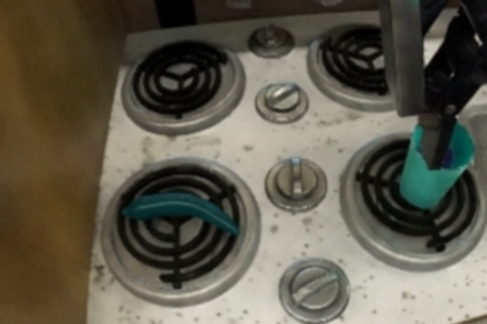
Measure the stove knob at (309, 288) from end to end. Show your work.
True span: about 3.5 cm
Opposite edges: (291, 285), (339, 293)
Span in pixels = sqrt((339 - 291)^2 + (293 - 285)^2) = 49 px
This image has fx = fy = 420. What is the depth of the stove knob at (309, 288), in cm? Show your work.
Depth = focal length * true span / span in pixels = 420 * 3.5 / 49 = 30.0 cm
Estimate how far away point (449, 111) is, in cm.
16.7
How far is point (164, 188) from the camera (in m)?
0.341
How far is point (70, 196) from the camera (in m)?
0.293
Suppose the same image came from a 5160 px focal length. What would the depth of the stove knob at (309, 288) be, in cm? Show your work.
Depth = focal length * true span / span in pixels = 5160 * 3.5 / 49 = 368.6 cm
